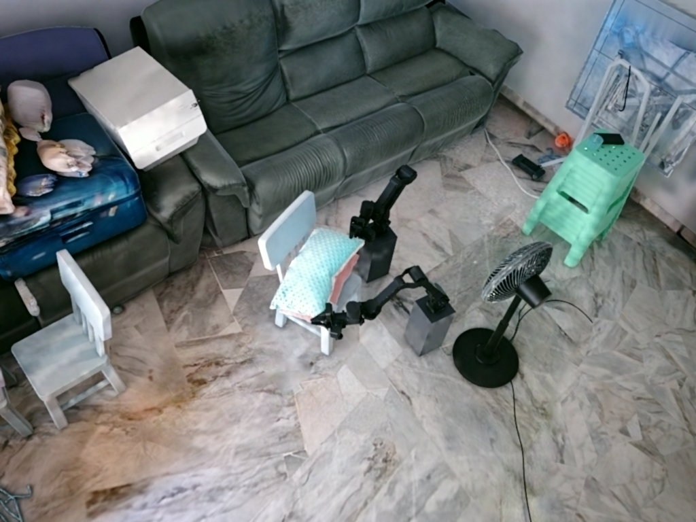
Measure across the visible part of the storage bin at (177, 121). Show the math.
Real size: about 52.4 cm
Opposite edges: (105, 61), (182, 150)
Size in the image = sqrt((182 - 105)^2 + (150 - 61)^2) = 118 px
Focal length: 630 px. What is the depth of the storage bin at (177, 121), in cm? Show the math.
Distance = focal length * real size / size in the image = 630 * 52.4 / 118 = 279.8 cm
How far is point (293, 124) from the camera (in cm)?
340.2
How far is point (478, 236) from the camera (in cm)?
363.1
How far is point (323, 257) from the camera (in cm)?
270.4
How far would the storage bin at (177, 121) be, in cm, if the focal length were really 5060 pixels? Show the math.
Distance = focal length * real size / size in the image = 5060 * 52.4 / 118 = 2247.0 cm
